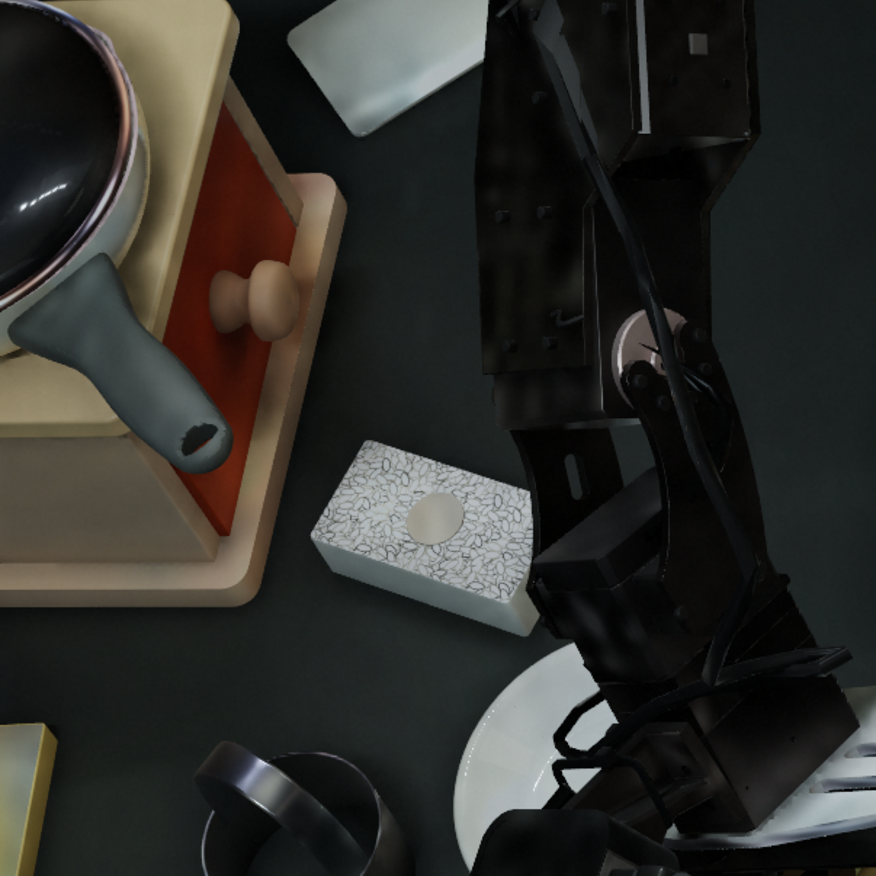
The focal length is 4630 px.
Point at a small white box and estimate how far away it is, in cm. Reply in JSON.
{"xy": [436, 542], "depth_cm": 136.8}
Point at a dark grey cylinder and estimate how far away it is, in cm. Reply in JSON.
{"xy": [298, 793], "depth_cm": 127.8}
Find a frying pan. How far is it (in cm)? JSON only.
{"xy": [172, 424], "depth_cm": 125.2}
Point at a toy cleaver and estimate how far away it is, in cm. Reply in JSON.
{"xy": [365, 50], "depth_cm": 150.1}
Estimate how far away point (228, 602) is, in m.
1.40
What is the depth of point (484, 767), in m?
1.33
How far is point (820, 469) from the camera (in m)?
1.37
